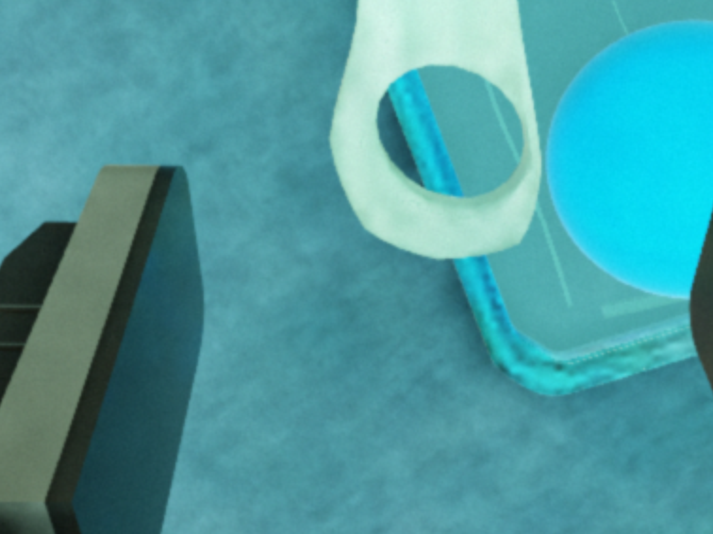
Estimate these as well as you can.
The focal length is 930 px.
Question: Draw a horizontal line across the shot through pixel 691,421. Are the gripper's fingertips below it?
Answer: No

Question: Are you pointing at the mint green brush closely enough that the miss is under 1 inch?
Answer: Yes

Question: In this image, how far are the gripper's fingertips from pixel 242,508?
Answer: 8.6 inches

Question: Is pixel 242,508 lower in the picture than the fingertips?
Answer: Yes

